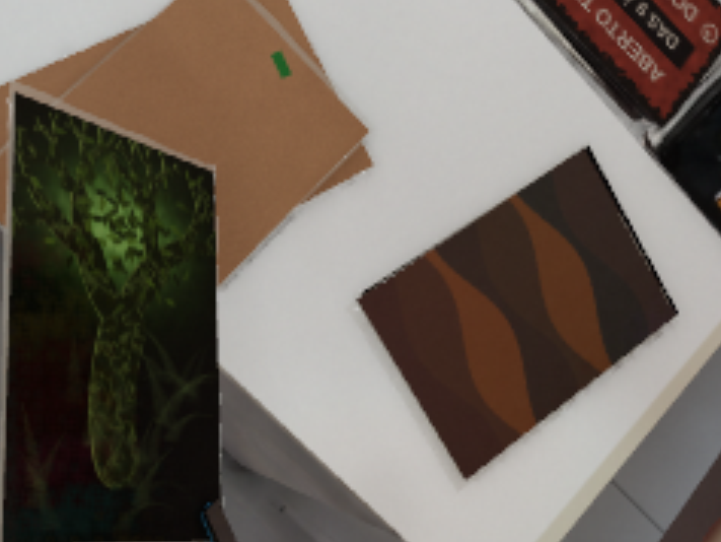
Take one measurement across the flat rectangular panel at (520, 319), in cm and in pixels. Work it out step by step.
Physical size ≈ 20.7 cm
Edges: (459, 230), (574, 399)
Size in pixels = √((574 − 459)² + (399 − 230)²) = 204 px
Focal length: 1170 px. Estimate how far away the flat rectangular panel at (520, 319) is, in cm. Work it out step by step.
Depth = focal length × physical size ÷ size in pixels = 1170 × 20.7 ÷ 204 = 118.7 cm
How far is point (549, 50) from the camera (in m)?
1.19
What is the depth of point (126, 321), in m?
0.81
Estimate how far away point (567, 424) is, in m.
1.17
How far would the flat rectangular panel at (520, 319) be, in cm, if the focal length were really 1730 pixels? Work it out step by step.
Depth = focal length × physical size ÷ size in pixels = 1730 × 20.7 ÷ 204 = 175.5 cm
